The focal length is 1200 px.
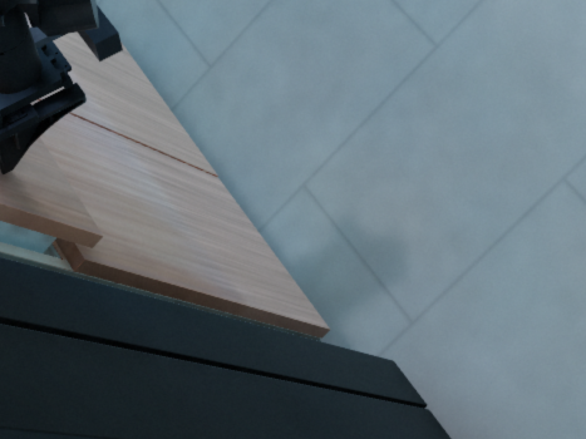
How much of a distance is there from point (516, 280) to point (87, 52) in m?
0.746

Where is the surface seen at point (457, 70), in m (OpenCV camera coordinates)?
(0.250, -0.227, 1.838)

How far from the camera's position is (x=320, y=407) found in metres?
1.432

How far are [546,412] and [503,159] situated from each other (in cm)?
37.1

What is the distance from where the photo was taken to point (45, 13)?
41.64 inches

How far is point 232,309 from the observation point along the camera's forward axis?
153.8 cm

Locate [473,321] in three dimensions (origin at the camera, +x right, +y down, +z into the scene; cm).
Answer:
(26.0, 14.7, 173.5)

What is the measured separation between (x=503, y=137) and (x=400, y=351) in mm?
351

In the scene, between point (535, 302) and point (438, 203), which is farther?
point (438, 203)

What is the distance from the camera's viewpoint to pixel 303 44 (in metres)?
2.000

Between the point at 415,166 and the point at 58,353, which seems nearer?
the point at 58,353

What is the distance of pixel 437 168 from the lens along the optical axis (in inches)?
71.62

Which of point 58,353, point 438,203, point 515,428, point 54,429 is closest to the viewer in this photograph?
point 54,429

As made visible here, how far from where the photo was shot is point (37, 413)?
3.155 feet

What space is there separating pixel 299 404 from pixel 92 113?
542 mm

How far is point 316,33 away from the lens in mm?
1990

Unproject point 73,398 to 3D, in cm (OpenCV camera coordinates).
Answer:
(-18.7, 15.2, 102.2)

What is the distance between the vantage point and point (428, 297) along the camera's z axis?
5.841 ft

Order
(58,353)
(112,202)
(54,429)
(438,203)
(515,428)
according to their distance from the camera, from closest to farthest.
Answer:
1. (54,429)
2. (58,353)
3. (112,202)
4. (515,428)
5. (438,203)

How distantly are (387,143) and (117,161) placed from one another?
0.468m

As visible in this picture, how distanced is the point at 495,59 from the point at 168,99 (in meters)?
0.613

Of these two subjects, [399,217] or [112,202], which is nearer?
[112,202]

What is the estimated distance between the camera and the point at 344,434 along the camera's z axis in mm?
1421
